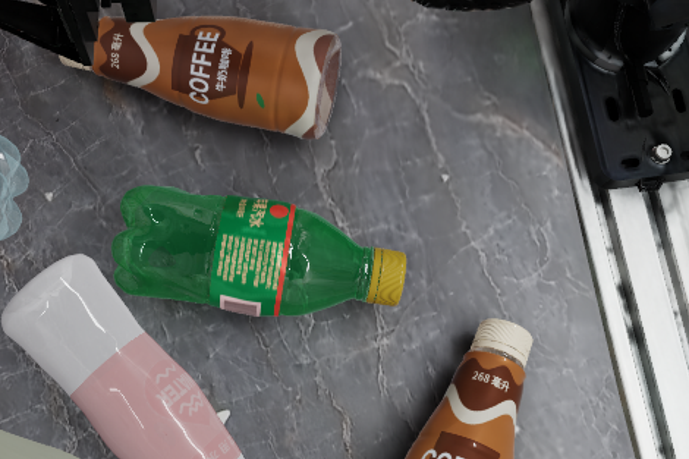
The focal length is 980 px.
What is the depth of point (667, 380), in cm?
55.6
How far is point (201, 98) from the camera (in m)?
0.550
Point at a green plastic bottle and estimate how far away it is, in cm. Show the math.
Location: (216, 264)
Edges: (114, 236), (372, 273)
Size in pixels = √((372 - 114)² + (273 - 236)²) = 261 px
Actual size ≈ 13.6 cm
Distance = focal length × actual size / size in pixels = 980 × 13.6 / 261 = 51.1 cm
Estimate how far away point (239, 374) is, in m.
0.549
